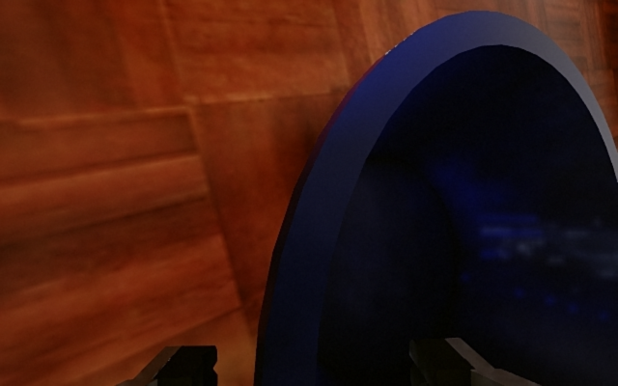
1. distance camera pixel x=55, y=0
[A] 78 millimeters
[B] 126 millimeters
[B]
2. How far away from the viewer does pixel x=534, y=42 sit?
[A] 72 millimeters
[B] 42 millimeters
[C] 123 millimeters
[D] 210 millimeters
[C]
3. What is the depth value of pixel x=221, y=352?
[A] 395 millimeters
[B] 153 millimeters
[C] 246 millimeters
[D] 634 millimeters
[B]
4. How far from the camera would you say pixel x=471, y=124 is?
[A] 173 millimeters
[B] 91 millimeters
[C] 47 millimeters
[A]
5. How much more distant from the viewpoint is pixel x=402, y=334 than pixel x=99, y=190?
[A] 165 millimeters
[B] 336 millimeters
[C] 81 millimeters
[C]
